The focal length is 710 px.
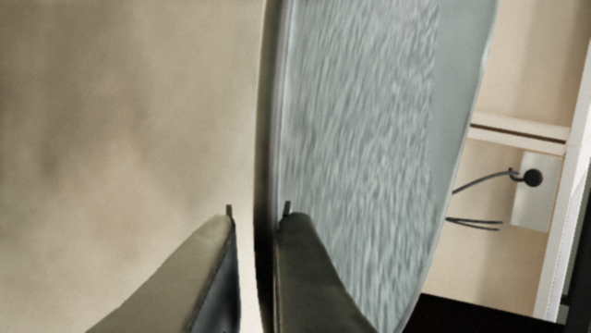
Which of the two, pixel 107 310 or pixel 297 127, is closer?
pixel 297 127

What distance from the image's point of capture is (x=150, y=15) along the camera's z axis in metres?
0.190

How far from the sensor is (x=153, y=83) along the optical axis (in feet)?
0.649

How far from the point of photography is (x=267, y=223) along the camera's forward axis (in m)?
0.096

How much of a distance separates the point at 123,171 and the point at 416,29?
103mm

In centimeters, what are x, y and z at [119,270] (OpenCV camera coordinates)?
(-5.0, 2.9, 20.0)

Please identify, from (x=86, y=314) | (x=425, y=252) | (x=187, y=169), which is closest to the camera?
(x=86, y=314)

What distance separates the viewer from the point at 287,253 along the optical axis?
8.8 centimetres

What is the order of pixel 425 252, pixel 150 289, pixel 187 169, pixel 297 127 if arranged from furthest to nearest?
pixel 425 252
pixel 187 169
pixel 297 127
pixel 150 289

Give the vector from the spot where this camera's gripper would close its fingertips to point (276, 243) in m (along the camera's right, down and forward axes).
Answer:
(0.003, -0.002, -0.017)

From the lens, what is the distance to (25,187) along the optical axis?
0.532 ft

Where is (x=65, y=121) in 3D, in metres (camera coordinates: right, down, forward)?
(-0.055, -0.011, 0.169)

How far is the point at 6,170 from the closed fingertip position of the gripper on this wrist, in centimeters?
7.5

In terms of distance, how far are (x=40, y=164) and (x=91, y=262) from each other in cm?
3.6

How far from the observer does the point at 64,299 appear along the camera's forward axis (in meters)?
0.181

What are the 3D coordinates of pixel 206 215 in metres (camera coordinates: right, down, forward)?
(-0.030, 0.017, 0.238)

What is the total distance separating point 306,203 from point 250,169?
0.115 meters

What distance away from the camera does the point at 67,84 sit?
168 mm

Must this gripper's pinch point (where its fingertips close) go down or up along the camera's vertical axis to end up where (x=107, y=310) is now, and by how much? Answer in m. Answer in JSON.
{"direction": "down", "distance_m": 0.028}

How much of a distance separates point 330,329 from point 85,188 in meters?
0.126

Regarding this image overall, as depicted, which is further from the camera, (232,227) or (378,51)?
(378,51)

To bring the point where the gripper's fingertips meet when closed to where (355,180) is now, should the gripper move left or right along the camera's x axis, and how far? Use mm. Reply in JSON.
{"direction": "right", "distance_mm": 23}

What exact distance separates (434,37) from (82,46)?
0.408 feet

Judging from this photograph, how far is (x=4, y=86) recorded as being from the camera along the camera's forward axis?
151mm

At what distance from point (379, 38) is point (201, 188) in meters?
0.077

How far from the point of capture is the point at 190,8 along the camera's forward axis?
207 millimetres

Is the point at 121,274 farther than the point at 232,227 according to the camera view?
Yes
